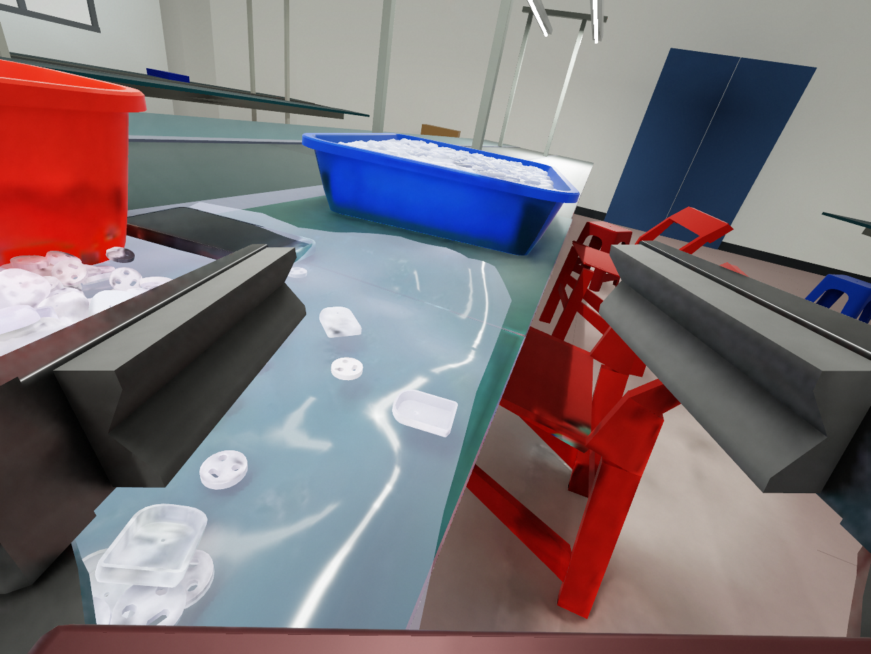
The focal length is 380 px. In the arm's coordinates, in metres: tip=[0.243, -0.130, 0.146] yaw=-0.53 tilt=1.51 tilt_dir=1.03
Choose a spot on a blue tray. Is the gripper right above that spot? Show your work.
Blue tray: pixel (422, 194)
Going straight down, the gripper lands at: (406, 477)
Offset right in the image ~ -0.021 m, after correcting for the viewing angle (in raw pixels, the point is right of the landing spot)
Offset up in the image ~ 0.411 m
Image right, in the arm's axes = (cos(yaw), sin(yaw)) = (cos(-0.53), sin(-0.53)) = (0.863, -0.506)
Image up, in the arm's axes = (-sin(yaw), cos(yaw)) = (0.506, 0.863)
Move = offset right * image right + offset up * image up = -0.021 * (0.863, -0.506) + 0.411 * (0.506, 0.863) = (0.190, 0.365) m
Goal = tip + move = (0.243, -0.130) + (0.190, 0.365) = (0.433, 0.235) m
Distance to move = sqrt(0.190**2 + 0.365**2) = 0.411 m
Lined up (within 0.02 m)? 0.411 >= 0.02, so no
